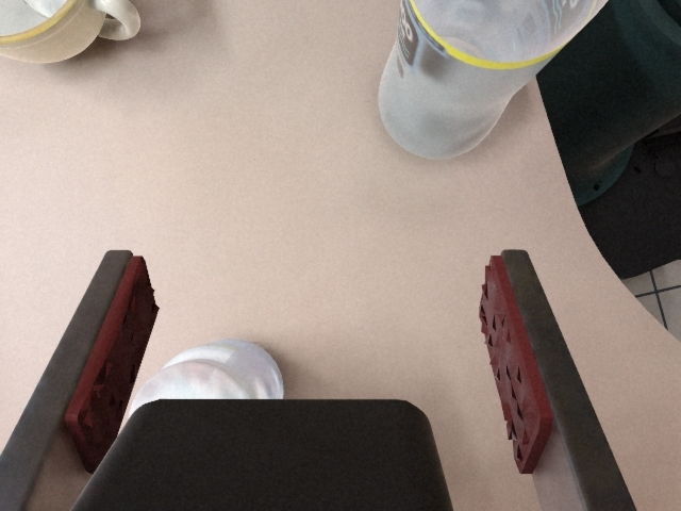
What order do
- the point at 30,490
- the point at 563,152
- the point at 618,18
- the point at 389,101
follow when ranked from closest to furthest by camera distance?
1. the point at 30,490
2. the point at 389,101
3. the point at 618,18
4. the point at 563,152

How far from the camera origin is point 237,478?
0.122ft

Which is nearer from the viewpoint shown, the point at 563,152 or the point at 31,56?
the point at 31,56

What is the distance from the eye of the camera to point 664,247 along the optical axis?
83.2cm

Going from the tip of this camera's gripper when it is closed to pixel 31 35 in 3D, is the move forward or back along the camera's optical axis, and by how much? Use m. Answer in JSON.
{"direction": "forward", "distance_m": 0.168}

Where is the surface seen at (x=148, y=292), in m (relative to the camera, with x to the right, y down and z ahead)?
(-0.040, 0.008, 0.124)

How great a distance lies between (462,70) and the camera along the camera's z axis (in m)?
0.228

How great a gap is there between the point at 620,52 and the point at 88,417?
0.513 m

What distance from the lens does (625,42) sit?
47.7 cm

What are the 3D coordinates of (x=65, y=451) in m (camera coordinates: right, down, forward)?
(-0.042, 0.030, 0.093)

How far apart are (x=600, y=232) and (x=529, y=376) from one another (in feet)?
2.649

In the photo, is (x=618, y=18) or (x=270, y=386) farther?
(x=618, y=18)

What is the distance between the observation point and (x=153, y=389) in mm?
244

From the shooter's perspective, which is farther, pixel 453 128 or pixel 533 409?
pixel 453 128

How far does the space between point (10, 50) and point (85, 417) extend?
28.3 centimetres

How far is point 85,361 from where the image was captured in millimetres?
100

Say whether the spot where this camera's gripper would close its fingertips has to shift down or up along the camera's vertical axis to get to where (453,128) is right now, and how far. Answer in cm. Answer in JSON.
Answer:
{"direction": "up", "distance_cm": 7.0}

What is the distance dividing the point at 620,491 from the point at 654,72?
0.486 meters

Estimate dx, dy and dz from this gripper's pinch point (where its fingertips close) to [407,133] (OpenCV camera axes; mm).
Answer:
(41, -73, 202)

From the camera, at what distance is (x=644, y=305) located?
3.603ft

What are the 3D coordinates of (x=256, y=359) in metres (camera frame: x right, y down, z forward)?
(-0.041, 0.051, 0.297)

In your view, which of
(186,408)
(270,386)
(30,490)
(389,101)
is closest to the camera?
(186,408)

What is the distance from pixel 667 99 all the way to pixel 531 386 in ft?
1.675

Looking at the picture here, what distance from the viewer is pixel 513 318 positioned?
0.355 ft

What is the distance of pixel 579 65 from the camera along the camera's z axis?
1.795 feet

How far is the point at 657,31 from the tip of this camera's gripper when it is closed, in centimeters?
42.3
